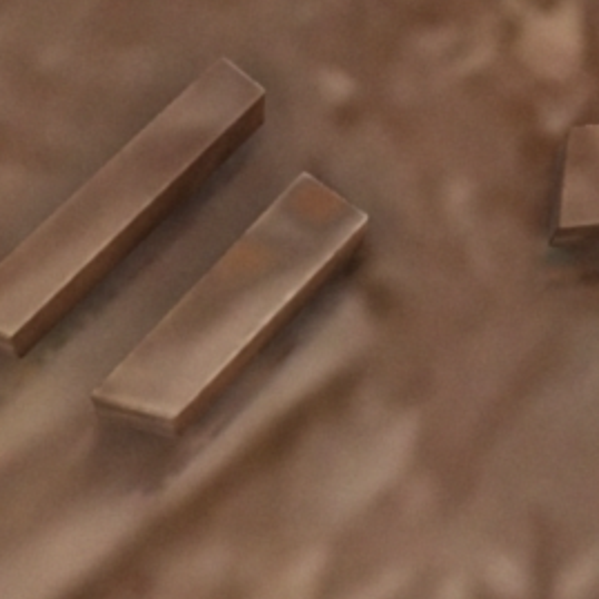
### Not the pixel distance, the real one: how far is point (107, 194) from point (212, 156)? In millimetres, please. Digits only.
15

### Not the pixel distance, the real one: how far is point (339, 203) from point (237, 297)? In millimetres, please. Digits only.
18

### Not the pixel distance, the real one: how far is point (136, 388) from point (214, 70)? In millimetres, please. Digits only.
45

